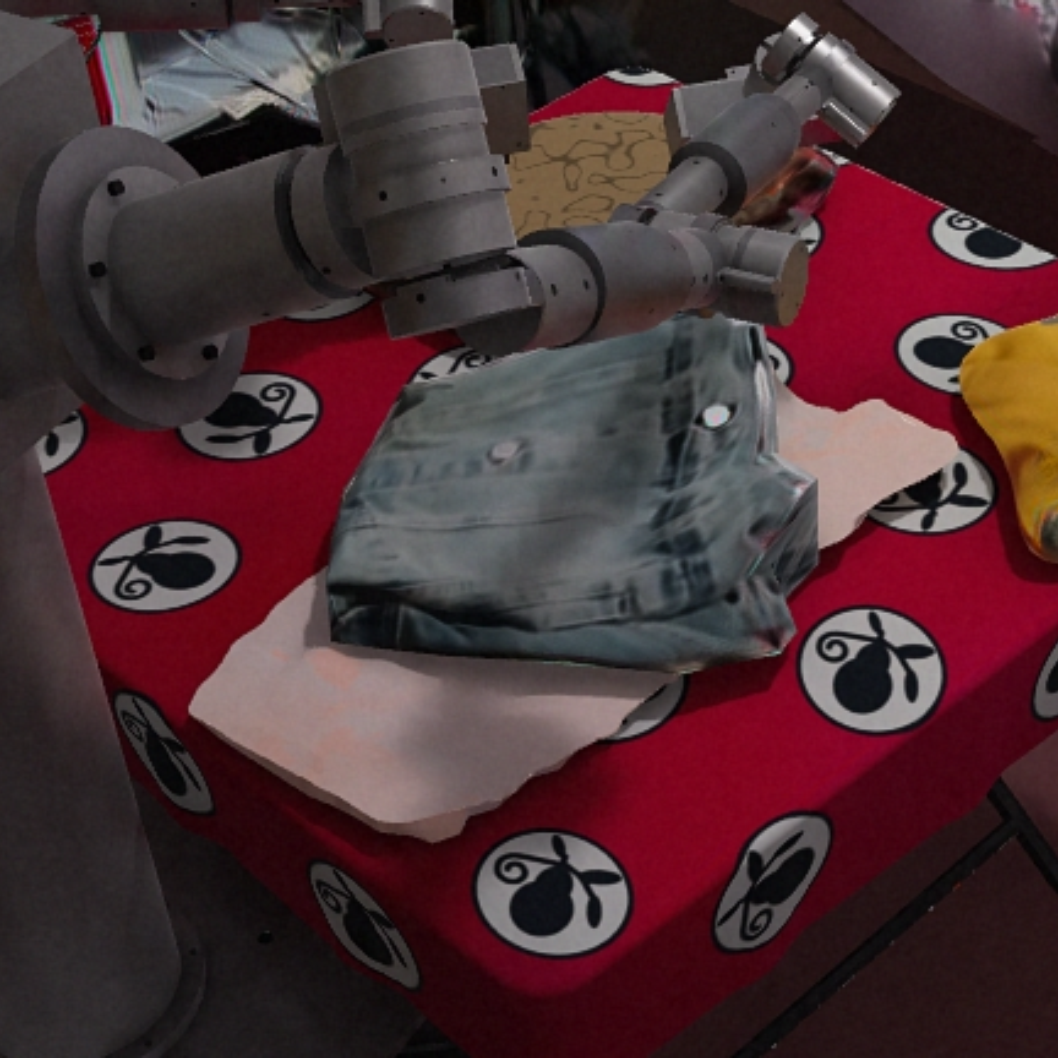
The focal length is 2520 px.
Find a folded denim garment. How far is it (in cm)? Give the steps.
Pixel: (530, 517)
Edges: (353, 473), (817, 500)
Apparent size = √((817 − 353)² + (500 − 473)²) = 465 px
Physical size ≈ 35.8 cm
Depth = focal length × physical size / apparent size = 2520 × 35.8 / 465 = 194.0 cm
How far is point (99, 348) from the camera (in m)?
1.324
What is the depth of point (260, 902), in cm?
197.1
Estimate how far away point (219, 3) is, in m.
1.854
